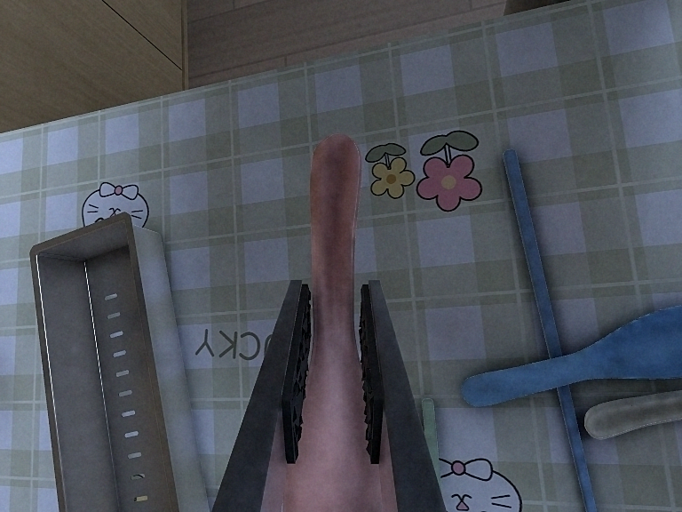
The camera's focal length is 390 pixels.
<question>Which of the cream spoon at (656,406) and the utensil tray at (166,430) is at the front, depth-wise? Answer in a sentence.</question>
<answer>Looking at the cream spoon at (656,406) and the utensil tray at (166,430), what sits nearer the lens is the cream spoon.</answer>
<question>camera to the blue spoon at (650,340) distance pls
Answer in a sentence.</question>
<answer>The blue spoon at (650,340) sits 22 centimeters from the camera.</answer>
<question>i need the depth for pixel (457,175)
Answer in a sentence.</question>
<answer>The image puts pixel (457,175) at a depth of 26 centimeters.</answer>
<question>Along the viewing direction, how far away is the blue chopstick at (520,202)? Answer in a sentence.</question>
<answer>The estimated depth of the blue chopstick at (520,202) from the camera is 24 centimeters.</answer>
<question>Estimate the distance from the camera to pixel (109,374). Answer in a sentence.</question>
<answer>The distance between the lens and pixel (109,374) is 31 centimeters.</answer>
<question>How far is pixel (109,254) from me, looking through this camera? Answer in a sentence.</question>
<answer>From the lens, pixel (109,254) is about 33 centimeters away.</answer>
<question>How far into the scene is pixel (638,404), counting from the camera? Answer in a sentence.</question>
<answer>From the viewpoint of this photo, pixel (638,404) is 22 centimeters away.</answer>
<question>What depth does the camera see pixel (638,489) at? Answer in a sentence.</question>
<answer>Pixel (638,489) sits 22 centimeters from the camera.</answer>
